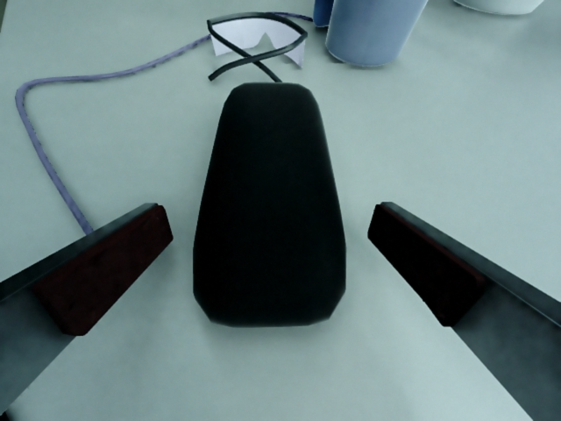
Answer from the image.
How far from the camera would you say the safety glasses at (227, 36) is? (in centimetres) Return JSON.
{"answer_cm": 15.9}
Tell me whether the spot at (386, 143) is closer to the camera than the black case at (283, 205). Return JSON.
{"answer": false}
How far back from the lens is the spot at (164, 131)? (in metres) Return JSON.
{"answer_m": 0.118}
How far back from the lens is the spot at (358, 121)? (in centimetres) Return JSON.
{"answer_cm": 12.7}
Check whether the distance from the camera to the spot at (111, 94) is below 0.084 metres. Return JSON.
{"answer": false}
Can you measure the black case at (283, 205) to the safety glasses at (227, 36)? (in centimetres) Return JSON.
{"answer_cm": 19.9}
